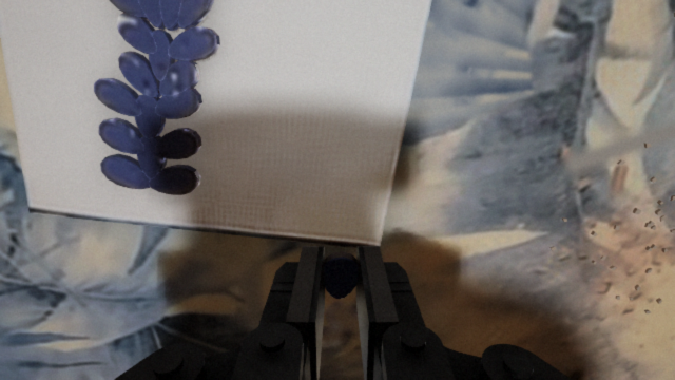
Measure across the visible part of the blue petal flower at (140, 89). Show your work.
Real size ≈ 3.7 cm
Endpoints: (93, 83), (201, 98)
Size in pixels = √((201 − 93)² + (98 − 83)²) = 109 px
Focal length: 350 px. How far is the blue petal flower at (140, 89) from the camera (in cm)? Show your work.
Distance = focal length × real size / size in pixels = 350 × 3.7 / 109 = 11.9 cm
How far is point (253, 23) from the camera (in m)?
0.123
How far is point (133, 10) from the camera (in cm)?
11.6
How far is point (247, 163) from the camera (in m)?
0.140
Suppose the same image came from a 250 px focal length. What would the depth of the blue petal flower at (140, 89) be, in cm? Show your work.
Distance = focal length × real size / size in pixels = 250 × 3.7 / 109 = 8.5 cm
